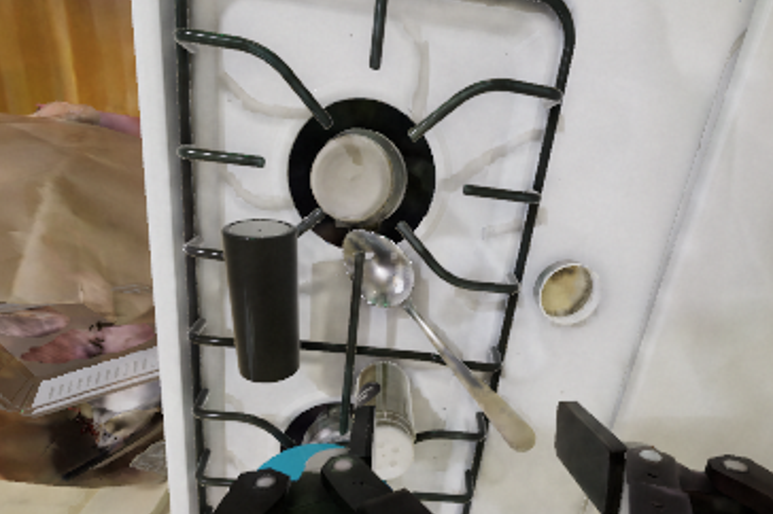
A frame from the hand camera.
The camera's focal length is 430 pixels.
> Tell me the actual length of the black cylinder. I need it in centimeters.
9.5 centimeters
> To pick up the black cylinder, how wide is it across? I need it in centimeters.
3.8 centimeters
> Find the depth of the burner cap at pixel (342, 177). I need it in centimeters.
28.8 centimeters
